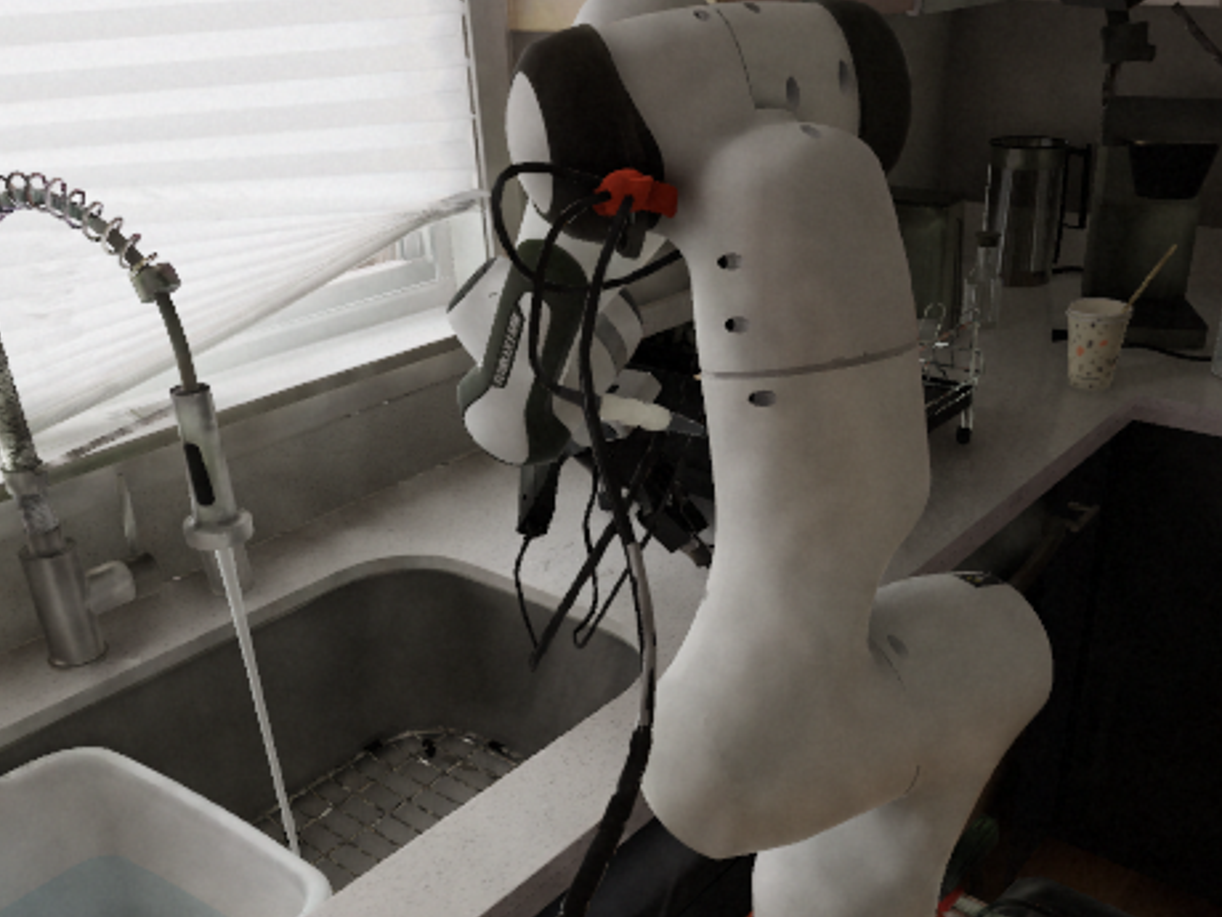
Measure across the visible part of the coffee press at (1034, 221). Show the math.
Real span ≈ 27.6 cm
Opposite edges: (1030, 287), (1041, 135)
Span in pixels = sqrt((1041 - 1030)^2 + (287 - 135)^2) = 152 px
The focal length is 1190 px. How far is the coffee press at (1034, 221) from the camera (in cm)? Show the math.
Distance = focal length * real span / span in pixels = 1190 * 27.6 / 152 = 216.1 cm
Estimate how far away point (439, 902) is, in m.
0.834
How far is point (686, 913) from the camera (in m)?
1.104
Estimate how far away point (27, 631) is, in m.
1.161
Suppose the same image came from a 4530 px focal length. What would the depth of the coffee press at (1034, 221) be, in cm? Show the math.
Distance = focal length * real span / span in pixels = 4530 * 27.6 / 152 = 822.6 cm
